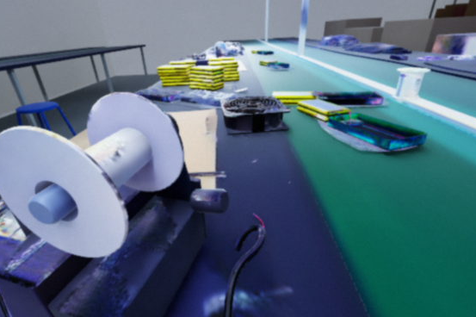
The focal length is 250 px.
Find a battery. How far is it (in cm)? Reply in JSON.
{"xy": [214, 72], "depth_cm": 82.8}
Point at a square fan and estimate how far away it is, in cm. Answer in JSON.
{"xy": [263, 118], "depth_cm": 47.9}
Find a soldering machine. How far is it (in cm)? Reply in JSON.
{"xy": [54, 245], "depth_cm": 13.1}
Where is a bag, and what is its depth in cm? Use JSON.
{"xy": [338, 133], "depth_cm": 46.3}
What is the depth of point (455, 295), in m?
0.188
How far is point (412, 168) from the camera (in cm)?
35.4
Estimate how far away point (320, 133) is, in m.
0.483
